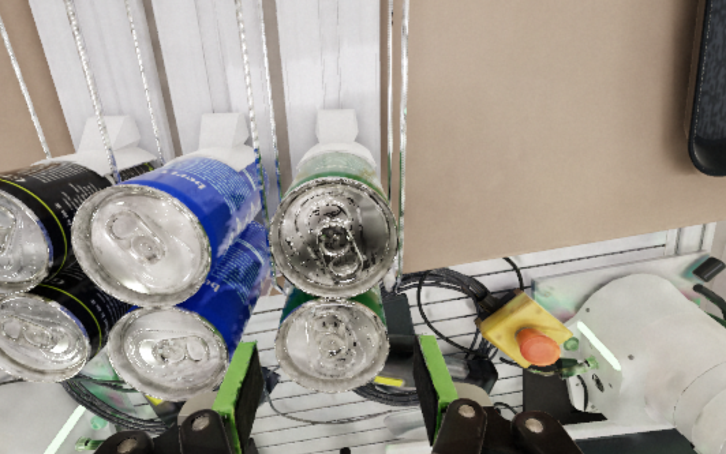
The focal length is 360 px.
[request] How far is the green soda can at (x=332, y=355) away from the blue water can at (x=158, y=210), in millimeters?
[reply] 95 mm
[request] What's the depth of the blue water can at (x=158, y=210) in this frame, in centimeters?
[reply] 14.0 cm
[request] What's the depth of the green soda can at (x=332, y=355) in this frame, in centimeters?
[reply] 16.4 cm
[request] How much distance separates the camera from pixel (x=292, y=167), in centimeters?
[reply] 26.5 cm
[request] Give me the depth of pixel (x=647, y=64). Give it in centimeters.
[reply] 26.6 cm
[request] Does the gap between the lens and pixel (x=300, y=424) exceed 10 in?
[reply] Yes
